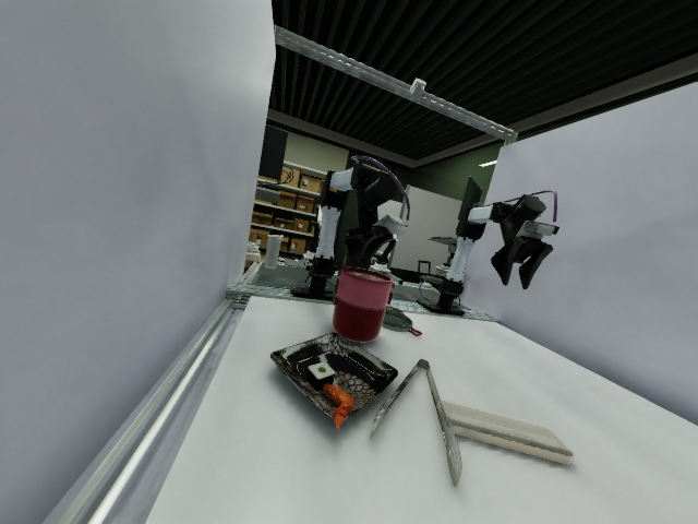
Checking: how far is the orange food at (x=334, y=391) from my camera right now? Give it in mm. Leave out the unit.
374
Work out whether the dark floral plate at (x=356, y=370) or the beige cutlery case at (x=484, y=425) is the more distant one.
dark floral plate
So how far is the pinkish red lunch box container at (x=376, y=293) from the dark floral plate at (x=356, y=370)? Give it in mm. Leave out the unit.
189
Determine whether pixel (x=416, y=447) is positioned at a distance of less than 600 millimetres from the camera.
yep
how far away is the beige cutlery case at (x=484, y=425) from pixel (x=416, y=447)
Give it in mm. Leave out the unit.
131
